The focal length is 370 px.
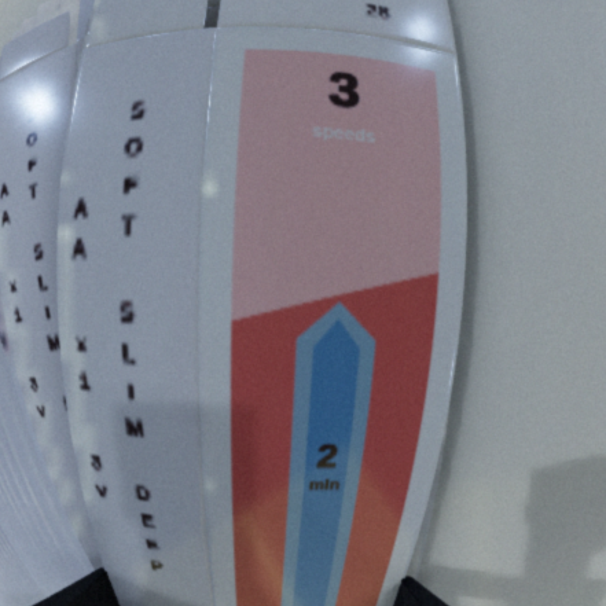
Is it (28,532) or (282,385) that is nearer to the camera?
(282,385)

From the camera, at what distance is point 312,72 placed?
0.188ft

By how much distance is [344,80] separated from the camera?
0.058m

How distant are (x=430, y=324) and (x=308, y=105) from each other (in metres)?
0.044

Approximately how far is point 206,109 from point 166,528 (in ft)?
0.270

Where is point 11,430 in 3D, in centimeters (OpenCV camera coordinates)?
(-8.3, 3.4, 7.6)

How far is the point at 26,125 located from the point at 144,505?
9.5 centimetres

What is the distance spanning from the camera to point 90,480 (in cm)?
6.1

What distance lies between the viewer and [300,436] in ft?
0.205

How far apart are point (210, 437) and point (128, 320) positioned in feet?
0.084

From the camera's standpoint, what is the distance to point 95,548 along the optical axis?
76 mm

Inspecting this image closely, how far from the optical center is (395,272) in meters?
0.061

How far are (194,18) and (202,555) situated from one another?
0.111 metres

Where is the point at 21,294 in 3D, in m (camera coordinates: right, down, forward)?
(-0.067, -0.004, 0.070)

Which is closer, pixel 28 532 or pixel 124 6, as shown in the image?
pixel 124 6

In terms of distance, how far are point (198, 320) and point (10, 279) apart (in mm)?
55

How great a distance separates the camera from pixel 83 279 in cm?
5.8

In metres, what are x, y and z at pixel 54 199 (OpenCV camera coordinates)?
(-0.056, -0.025, 0.069)

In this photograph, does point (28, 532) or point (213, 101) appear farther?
point (28, 532)

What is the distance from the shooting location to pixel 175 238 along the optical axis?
0.058m

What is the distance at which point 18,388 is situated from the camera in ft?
0.246
